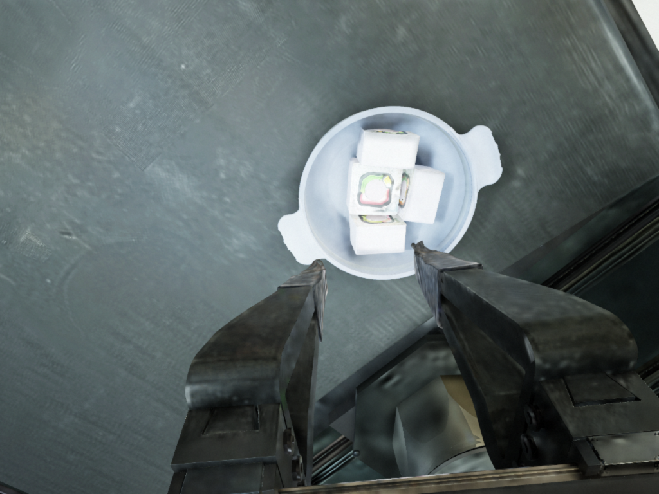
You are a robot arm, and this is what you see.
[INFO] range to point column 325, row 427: 39.9 centimetres.
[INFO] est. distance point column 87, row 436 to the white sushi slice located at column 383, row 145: 42.0 centimetres.
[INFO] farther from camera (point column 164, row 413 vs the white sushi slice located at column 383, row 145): Point column 164, row 413.
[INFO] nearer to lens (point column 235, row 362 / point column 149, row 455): Point column 235, row 362.
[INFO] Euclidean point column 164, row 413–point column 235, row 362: 36.8 centimetres.
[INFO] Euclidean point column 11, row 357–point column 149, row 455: 17.1 centimetres.
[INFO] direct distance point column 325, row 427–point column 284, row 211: 25.0 centimetres.
